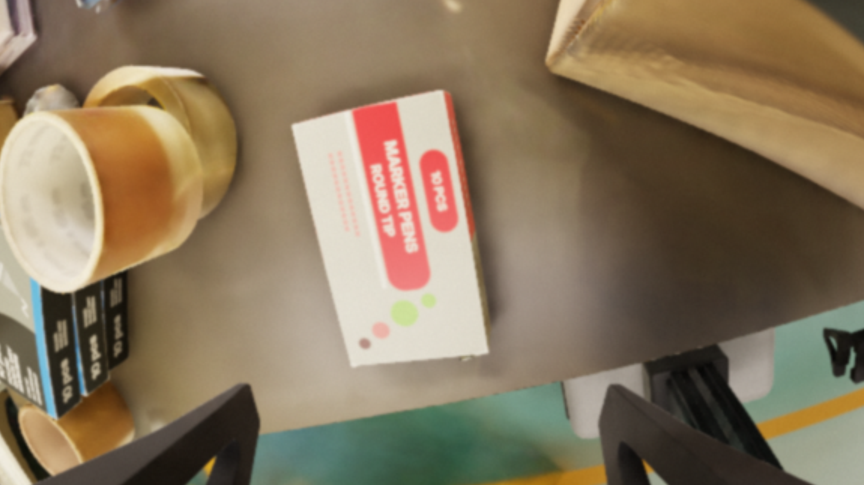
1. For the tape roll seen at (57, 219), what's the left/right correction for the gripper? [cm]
Maybe 20.3 cm left.
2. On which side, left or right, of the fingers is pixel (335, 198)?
Left!
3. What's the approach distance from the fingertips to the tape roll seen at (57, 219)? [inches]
About 4.5 in along the axis.
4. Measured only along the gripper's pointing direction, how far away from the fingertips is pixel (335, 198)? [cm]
14.6 cm or so.
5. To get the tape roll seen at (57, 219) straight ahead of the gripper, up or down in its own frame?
Move the gripper up.
